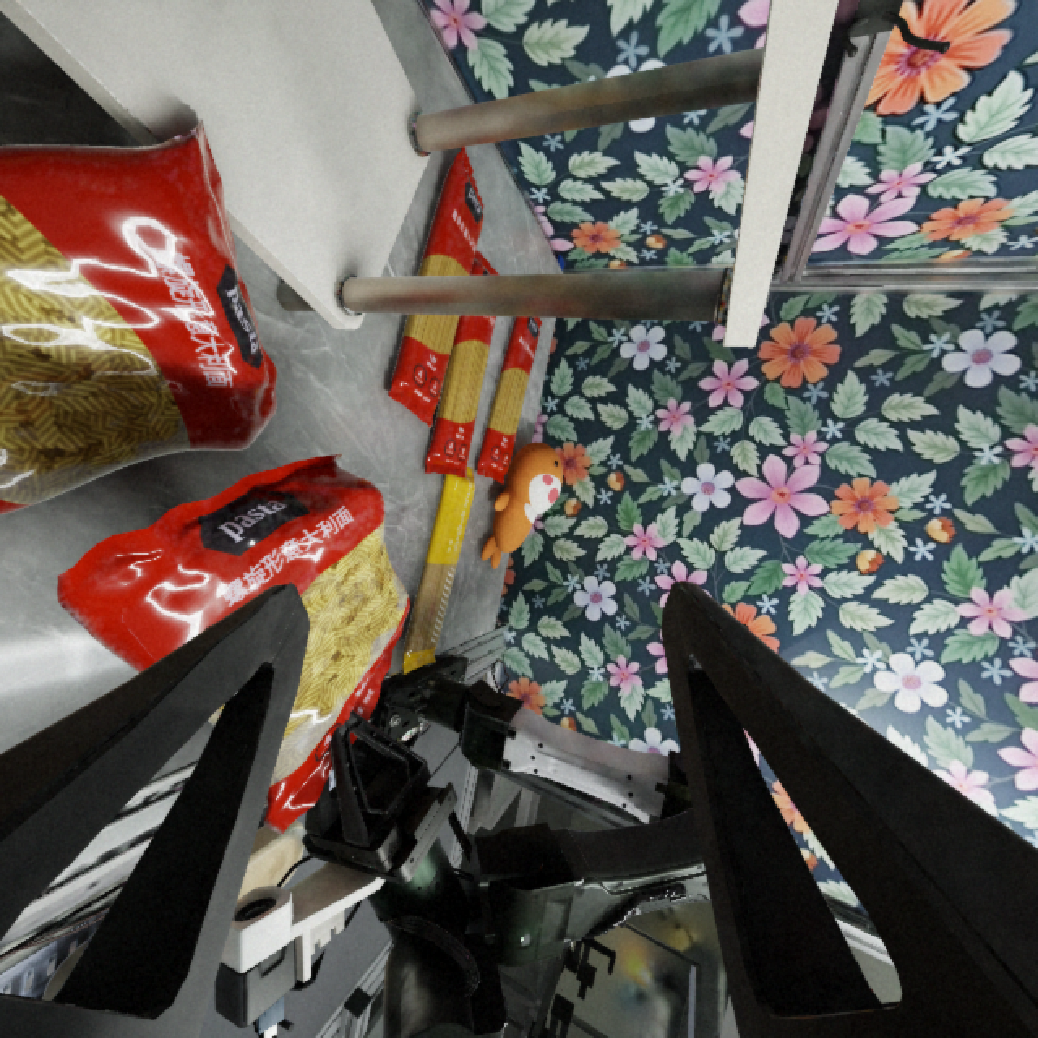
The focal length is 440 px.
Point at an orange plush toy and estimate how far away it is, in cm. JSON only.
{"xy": [536, 477], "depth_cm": 74.8}
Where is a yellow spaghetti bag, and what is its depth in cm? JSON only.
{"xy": [448, 529], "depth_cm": 62.6}
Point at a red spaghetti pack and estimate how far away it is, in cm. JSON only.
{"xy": [459, 190], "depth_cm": 49.4}
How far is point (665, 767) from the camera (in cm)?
51.5
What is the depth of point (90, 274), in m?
0.206
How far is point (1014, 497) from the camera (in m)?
0.649
